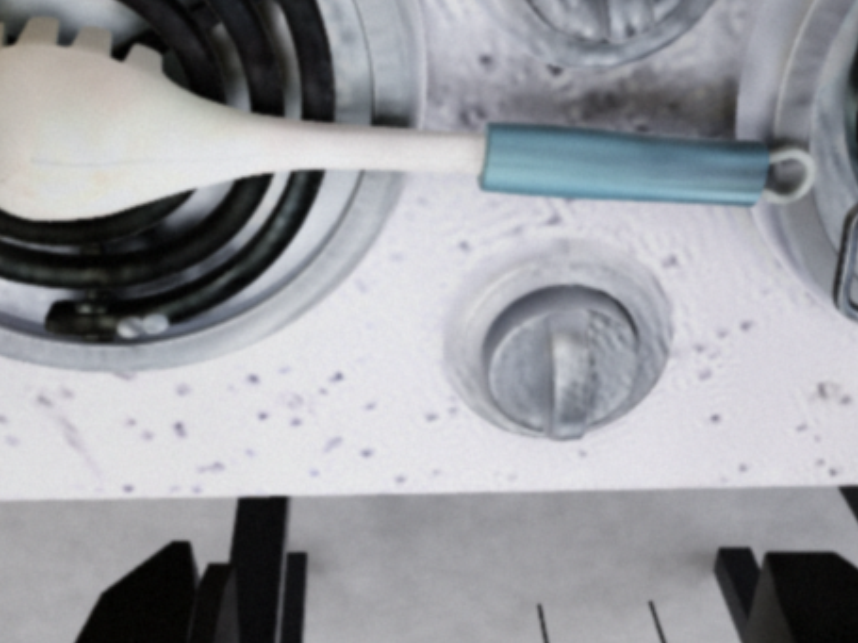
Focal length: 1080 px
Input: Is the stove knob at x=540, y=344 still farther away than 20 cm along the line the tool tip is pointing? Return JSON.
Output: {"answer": false}
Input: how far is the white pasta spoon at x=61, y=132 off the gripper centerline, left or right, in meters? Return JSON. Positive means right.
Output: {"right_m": -0.070}
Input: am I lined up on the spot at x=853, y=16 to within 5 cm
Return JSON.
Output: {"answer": false}
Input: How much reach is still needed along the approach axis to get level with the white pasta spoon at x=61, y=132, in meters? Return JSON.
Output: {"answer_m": 0.090}
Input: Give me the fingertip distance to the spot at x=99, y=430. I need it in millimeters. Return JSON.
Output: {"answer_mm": 172}
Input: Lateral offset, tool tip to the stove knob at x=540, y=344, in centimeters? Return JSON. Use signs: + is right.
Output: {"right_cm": 1.8}
